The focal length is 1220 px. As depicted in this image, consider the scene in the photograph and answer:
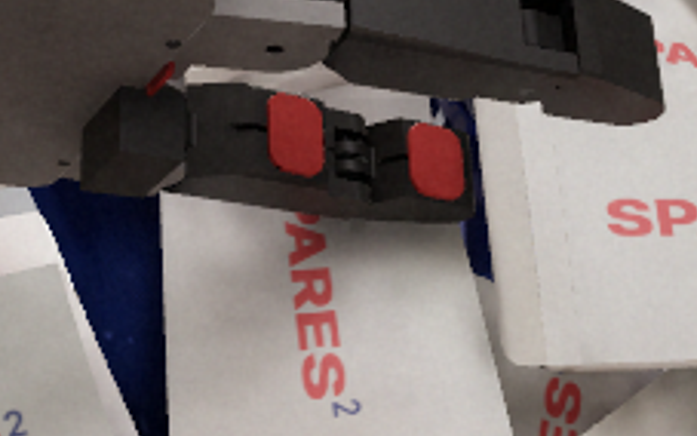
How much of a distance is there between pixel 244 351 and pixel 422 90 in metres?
0.16

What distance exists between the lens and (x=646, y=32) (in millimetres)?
454

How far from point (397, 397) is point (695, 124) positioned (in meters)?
0.19

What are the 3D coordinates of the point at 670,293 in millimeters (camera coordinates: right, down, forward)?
(140, 33, 523)

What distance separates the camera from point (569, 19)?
430 millimetres

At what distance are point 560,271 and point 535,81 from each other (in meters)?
0.12

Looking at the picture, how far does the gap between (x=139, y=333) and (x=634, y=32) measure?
26.0 centimetres

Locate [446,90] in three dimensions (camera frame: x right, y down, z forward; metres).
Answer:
(0.034, -0.044, 0.425)

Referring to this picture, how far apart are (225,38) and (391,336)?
7.62 inches

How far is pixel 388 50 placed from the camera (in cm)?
39.3

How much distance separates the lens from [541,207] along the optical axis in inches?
20.63

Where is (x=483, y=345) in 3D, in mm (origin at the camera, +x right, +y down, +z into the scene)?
(58, 55, 529)

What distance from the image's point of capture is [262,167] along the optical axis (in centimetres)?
49.8

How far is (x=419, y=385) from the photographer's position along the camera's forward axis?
51.6cm

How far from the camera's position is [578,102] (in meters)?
0.44

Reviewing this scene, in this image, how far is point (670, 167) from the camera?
0.54 meters

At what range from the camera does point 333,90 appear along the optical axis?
24.65 inches
